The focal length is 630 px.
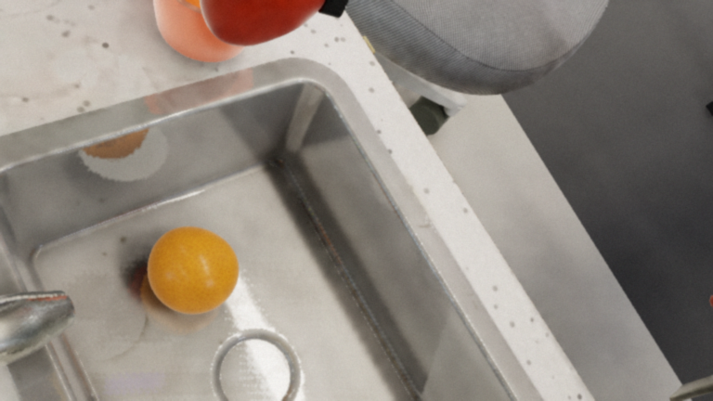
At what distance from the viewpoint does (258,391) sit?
0.312 meters

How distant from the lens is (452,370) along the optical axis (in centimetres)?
30.8

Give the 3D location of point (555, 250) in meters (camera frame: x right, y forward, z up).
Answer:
(0.340, 1.069, -0.085)

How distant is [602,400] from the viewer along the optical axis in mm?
976

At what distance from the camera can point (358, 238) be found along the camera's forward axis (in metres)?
0.334

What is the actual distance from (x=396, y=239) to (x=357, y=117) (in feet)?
0.212

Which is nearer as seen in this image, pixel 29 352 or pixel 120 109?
pixel 29 352

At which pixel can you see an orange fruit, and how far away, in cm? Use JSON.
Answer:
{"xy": [204, 275], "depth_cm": 28.3}

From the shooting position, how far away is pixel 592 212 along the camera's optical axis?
3.737ft

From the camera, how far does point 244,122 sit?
12.45 inches

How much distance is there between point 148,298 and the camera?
0.309 m

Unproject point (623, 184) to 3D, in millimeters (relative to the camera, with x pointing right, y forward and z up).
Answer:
(512, 1199, 31)

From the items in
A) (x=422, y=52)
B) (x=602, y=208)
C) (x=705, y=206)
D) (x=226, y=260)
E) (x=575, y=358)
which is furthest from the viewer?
(x=705, y=206)

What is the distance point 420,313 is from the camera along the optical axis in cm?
31.3

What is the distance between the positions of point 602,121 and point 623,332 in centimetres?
43.6

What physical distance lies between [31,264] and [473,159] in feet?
2.870

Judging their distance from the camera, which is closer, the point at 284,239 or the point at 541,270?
the point at 284,239

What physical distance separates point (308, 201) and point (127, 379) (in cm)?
13.4
